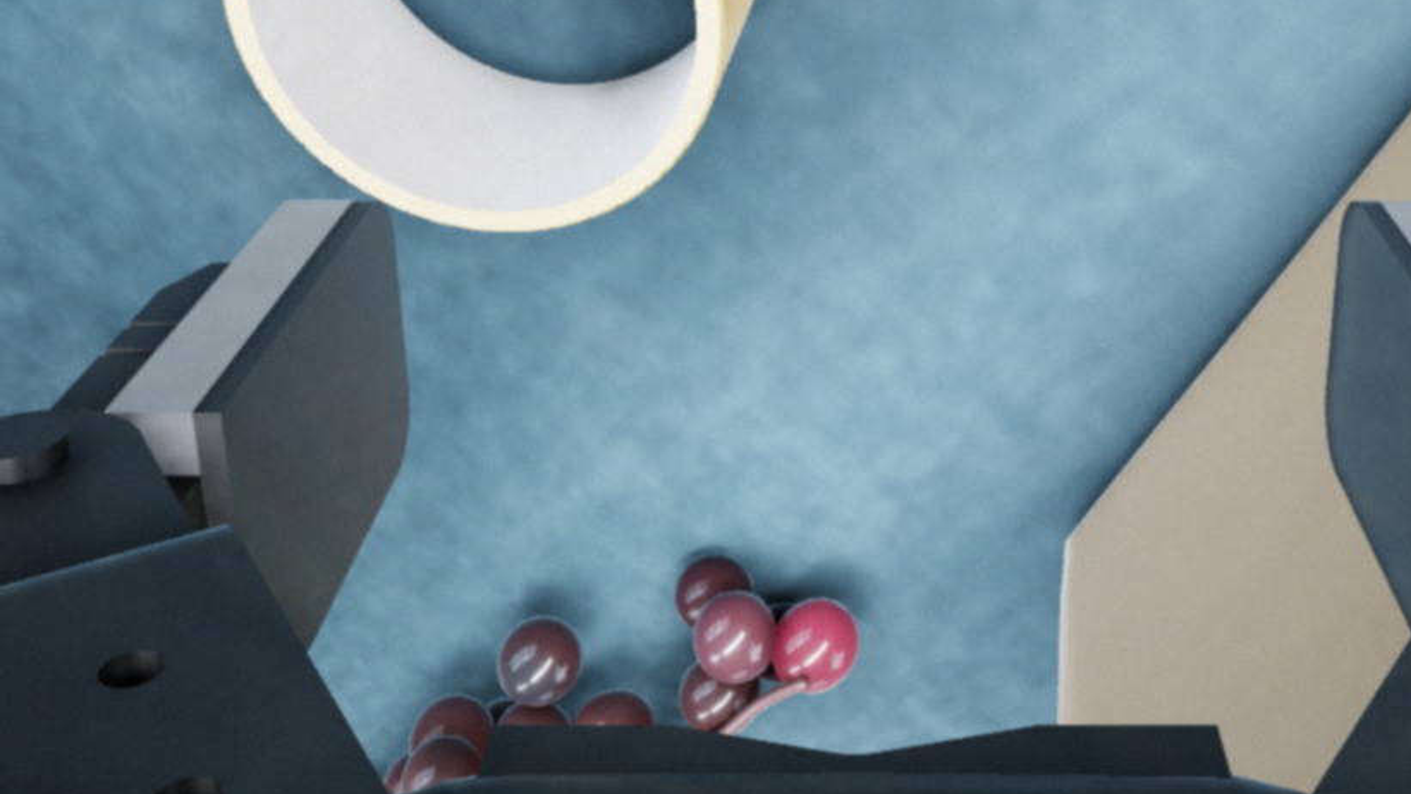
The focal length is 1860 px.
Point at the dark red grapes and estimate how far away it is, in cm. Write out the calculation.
Position in the image: (748, 643)
Opposite edges: (694, 645), (858, 638)
Span in the image = √((858 − 694)² + (645 − 638)²) = 164 px
Real span ≈ 3.6 cm
Distance = focal length × real span / span in the image = 1860 × 3.6 / 164 = 40.8 cm
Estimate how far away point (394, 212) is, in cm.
39.5
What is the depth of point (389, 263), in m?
0.140
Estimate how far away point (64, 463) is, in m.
0.097
